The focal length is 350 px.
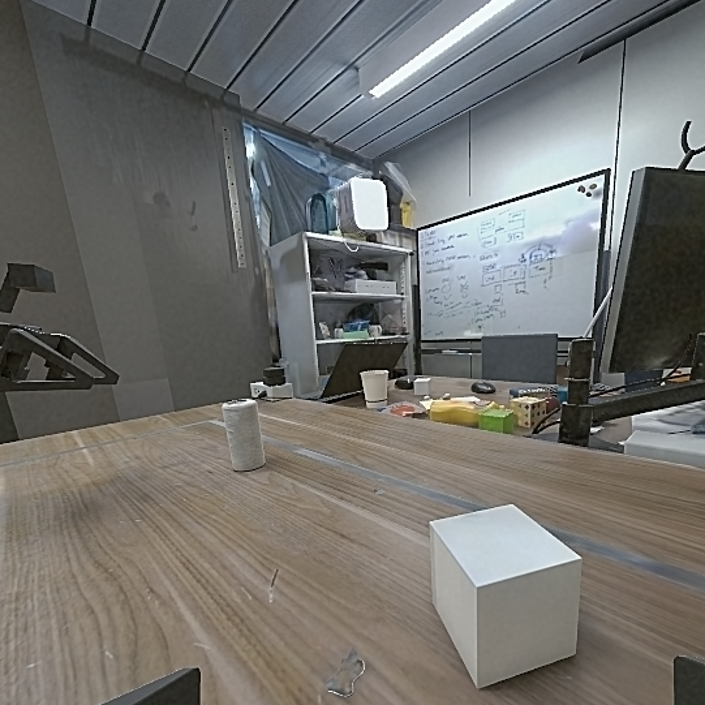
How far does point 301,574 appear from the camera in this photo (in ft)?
0.89

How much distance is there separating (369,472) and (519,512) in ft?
0.91

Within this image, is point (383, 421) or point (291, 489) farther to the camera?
point (383, 421)

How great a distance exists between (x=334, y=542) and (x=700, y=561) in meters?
0.31

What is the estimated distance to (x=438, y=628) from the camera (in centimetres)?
19.6

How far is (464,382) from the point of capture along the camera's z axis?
53.78 inches

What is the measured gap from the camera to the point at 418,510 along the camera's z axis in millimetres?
349

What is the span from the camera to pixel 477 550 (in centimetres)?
17.9

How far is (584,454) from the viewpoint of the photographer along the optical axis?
44.8cm

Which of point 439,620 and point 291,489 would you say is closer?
point 439,620

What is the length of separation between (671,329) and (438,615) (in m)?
0.78

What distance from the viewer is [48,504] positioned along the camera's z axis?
1.556 feet

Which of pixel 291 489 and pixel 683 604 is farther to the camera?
pixel 291 489

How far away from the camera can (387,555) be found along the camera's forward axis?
27.9 cm

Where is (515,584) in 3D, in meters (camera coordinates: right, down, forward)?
(0.087, 0.124, 0.154)

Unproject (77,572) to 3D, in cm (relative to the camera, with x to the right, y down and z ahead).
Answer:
(-24.2, 20.5, 31.4)

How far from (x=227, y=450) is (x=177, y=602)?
38.7 cm
